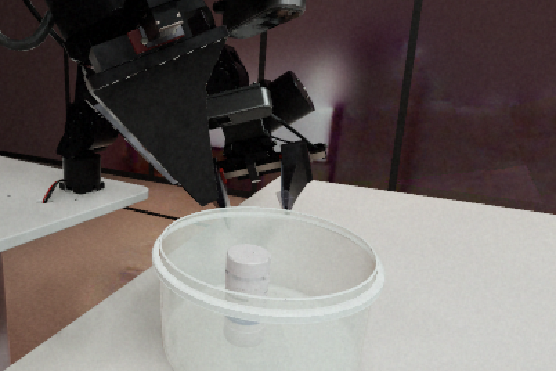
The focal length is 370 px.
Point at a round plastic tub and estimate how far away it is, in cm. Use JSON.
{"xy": [252, 345], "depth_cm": 19.7}
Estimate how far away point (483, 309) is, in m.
0.328
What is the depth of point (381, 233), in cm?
49.6
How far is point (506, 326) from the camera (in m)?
0.305
